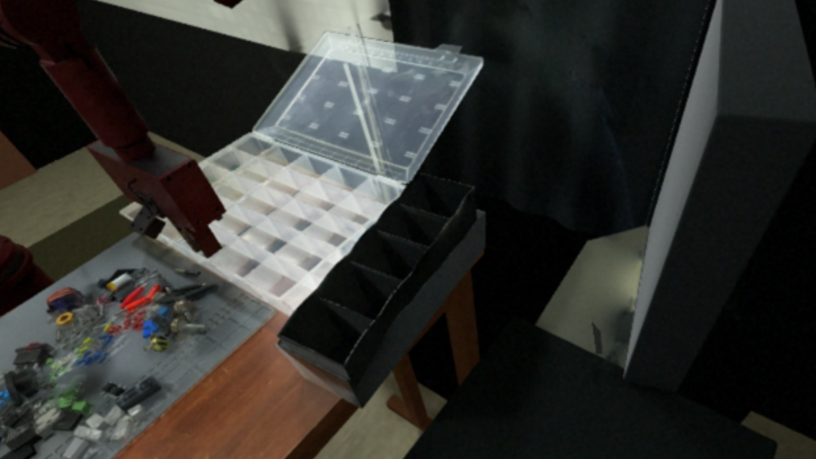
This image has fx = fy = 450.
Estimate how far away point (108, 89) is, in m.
0.438
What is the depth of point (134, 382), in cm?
50.5
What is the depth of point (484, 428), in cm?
50.0
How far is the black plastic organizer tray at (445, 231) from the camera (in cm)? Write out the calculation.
Physical span ≈ 28.8 cm
Opposite edges: (312, 381), (461, 183)
Span in pixels = √((461 - 312)² + (381 - 183)²) = 248 px
Distance from the camera = focal length · physical span / span in pixels = 450 · 28.8 / 248 = 52.3 cm
